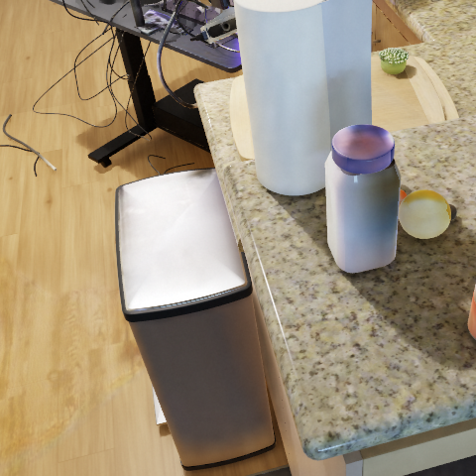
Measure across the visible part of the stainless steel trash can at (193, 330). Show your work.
True size ≈ 76.1 cm
Endpoints: (159, 174), (224, 465)
Size in the image = √((224 - 159)² + (465 - 174)²) = 298 px
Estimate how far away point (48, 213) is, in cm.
244.0
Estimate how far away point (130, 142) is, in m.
2.643
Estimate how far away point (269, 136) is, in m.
0.860
